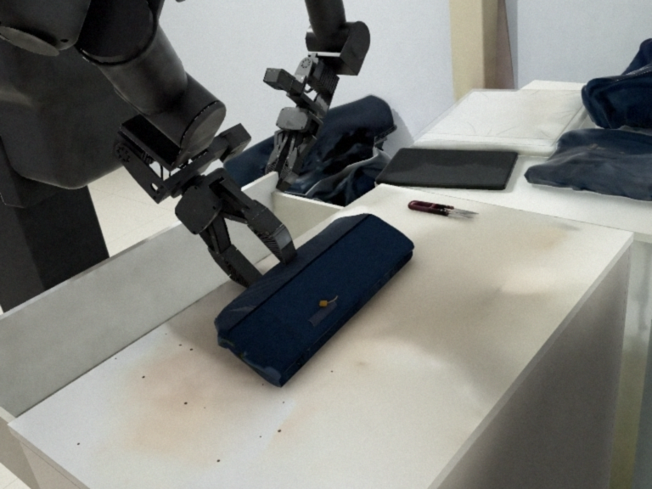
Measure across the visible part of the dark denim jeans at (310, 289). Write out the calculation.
Real size: about 10.7 cm
Endpoints: (287, 265), (345, 324)
Apparent size = sqrt((345 - 287)^2 + (324 - 265)^2) = 83 px
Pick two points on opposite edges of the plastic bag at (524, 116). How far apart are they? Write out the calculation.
Real size: about 30.5 cm
Endpoints: (438, 115), (573, 118)
Apparent size = sqrt((573 - 438)^2 + (118 - 115)^2) = 135 px
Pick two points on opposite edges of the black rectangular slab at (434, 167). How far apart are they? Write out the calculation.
Real size: about 25.3 cm
Endpoints: (385, 166), (512, 171)
Apparent size = sqrt((512 - 385)^2 + (171 - 166)^2) = 127 px
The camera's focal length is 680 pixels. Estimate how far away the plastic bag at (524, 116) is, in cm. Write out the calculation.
Distance = focal length * real size / apparent size = 680 * 30.5 / 135 = 153.6 cm
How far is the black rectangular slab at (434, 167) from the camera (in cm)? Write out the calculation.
Distance = focal length * real size / apparent size = 680 * 25.3 / 127 = 135.5 cm
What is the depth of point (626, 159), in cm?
122.9
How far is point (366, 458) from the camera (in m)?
0.642
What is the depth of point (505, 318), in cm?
81.1
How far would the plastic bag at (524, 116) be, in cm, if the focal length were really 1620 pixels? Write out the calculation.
Distance = focal length * real size / apparent size = 1620 * 30.5 / 135 = 366.0 cm
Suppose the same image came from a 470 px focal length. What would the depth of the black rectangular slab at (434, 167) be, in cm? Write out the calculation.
Distance = focal length * real size / apparent size = 470 * 25.3 / 127 = 93.6 cm
